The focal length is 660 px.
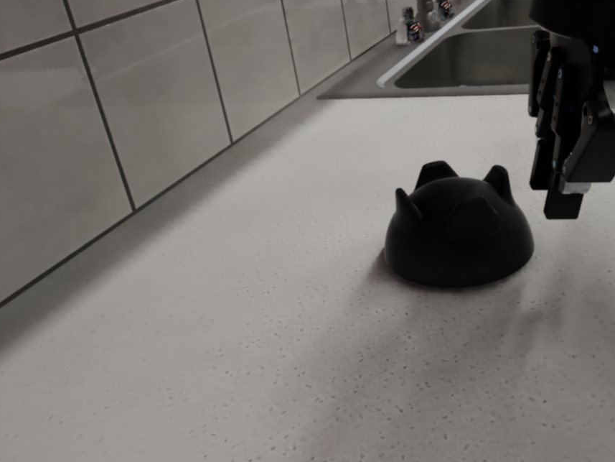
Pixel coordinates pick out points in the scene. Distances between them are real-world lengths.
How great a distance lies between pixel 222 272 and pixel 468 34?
0.891 metres

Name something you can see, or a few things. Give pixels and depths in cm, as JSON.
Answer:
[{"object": "black bowl", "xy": [438, 236], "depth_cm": 49.6}]

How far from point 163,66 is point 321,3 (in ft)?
1.379

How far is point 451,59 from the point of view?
1.281m

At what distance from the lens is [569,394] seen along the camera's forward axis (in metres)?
0.383

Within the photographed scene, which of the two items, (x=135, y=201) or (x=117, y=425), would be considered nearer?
(x=117, y=425)

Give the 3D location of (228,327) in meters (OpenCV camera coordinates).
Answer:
(-0.061, 0.074, 0.511)

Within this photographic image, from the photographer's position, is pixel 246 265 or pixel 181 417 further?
pixel 246 265

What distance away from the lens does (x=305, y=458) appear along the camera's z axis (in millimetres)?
379

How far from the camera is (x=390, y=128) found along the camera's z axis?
0.846 m

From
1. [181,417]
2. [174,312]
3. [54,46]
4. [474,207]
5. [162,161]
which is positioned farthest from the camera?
[162,161]

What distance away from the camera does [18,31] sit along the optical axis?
1.961ft

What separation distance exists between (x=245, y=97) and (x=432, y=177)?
430 millimetres

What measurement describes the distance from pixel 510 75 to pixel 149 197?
815mm

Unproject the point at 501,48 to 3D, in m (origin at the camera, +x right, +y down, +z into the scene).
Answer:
(0.375, -0.352, 1.256)

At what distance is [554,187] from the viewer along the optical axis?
42.0 cm

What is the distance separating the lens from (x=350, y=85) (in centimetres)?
104.8

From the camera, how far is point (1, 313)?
1.958 ft
